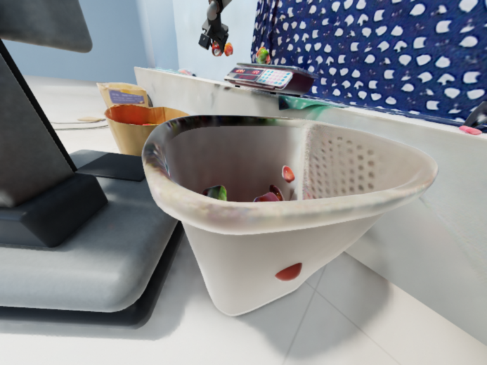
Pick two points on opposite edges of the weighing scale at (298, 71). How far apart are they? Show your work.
True span ≈ 33.6 cm
Edge pixels: (245, 62), (316, 74)
Span in the image = √((316 - 245)² + (74 - 62)²) = 72 px
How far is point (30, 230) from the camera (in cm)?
23.1
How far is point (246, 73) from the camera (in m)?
0.659
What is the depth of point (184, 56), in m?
1.493
